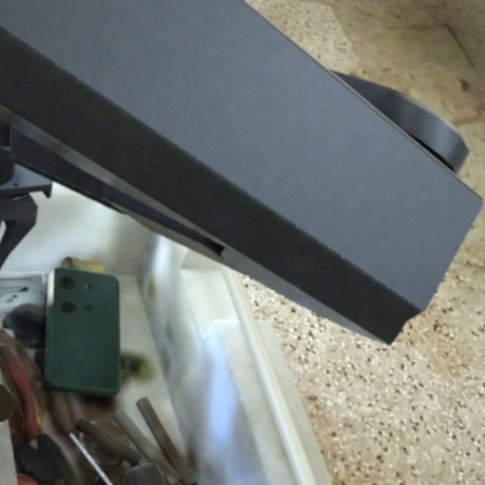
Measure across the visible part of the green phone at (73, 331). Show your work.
Actual size ≈ 8.4 cm
Endpoints: (47, 331), (120, 331)
Size in the image = 120 - 47 = 73 px
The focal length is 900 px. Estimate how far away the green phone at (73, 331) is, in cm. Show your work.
Distance = focal length * actual size / size in the image = 900 * 8.4 / 73 = 103.6 cm
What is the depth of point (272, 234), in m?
0.400
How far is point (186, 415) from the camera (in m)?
0.988
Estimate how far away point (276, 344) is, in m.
0.928
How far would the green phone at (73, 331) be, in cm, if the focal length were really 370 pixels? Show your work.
Distance = focal length * actual size / size in the image = 370 * 8.4 / 73 = 42.6 cm
